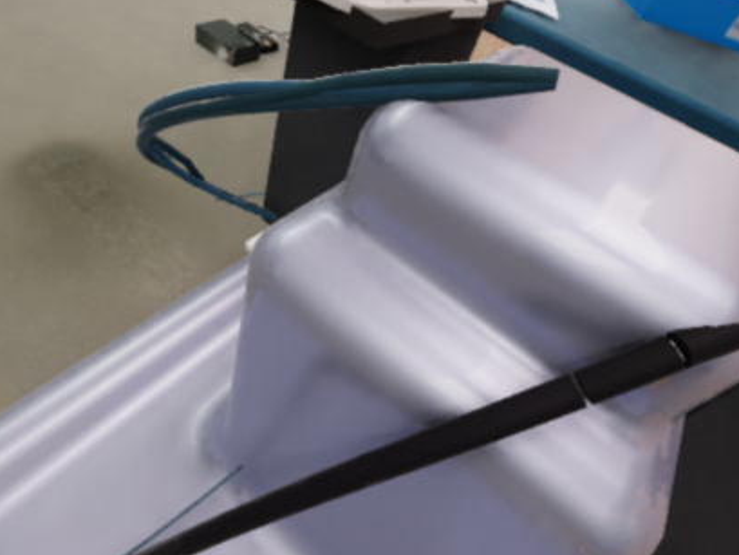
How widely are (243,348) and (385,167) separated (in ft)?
0.537

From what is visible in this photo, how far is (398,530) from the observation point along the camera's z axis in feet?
1.014

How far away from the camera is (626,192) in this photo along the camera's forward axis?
224 mm

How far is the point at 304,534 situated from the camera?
41.7cm

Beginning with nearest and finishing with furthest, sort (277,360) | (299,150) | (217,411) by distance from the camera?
(277,360) → (217,411) → (299,150)

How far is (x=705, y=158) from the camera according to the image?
0.279m

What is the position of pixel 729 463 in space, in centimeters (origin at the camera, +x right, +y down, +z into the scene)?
(28.7, 14.7, 40.1)

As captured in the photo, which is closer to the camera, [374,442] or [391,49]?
[374,442]

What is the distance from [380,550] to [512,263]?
0.243 meters

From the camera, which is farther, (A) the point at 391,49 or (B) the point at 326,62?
(B) the point at 326,62

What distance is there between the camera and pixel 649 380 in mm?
192

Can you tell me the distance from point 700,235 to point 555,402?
0.332 ft

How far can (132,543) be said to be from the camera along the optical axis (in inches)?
15.68

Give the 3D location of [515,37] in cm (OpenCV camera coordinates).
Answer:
(15.7, -26.2, 50.0)

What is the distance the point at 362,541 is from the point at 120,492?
22.9 centimetres

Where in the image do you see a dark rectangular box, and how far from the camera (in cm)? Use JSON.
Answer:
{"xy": [221, 31], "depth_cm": 170.8}

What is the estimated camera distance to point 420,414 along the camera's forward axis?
0.232m

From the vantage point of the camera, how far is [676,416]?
0.224m
